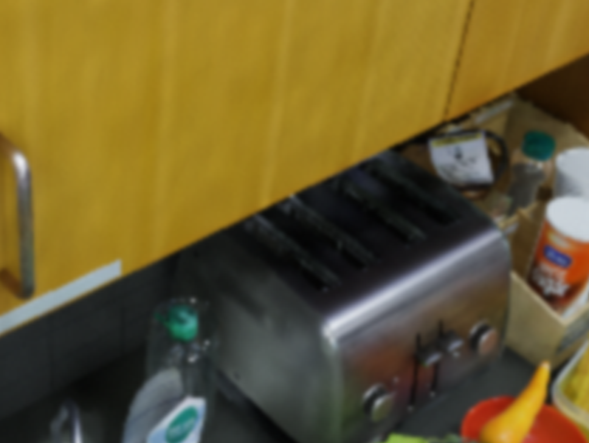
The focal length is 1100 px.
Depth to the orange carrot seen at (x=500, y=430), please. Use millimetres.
1181 millimeters

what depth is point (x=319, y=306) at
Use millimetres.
1101 millimeters

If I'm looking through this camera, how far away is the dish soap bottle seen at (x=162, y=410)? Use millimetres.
1059 millimeters

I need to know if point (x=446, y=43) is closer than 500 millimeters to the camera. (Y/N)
N

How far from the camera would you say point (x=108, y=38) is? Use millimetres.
590 millimeters

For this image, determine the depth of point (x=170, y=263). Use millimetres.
1271 millimeters

